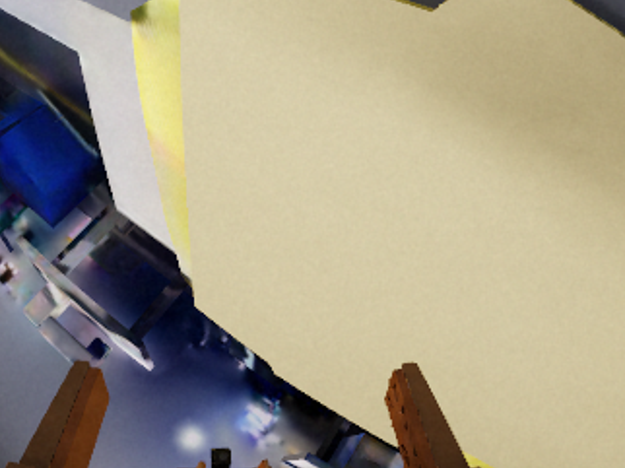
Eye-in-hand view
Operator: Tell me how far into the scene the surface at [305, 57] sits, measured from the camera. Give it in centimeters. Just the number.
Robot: 19.0
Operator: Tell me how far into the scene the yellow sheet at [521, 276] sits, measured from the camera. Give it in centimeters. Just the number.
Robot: 22.1
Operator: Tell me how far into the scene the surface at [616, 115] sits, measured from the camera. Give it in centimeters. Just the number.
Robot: 13.4
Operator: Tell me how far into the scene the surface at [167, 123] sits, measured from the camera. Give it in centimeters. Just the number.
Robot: 29.7
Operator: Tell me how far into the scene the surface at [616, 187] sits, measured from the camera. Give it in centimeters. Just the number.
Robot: 15.4
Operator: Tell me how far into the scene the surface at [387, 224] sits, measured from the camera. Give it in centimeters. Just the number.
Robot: 24.7
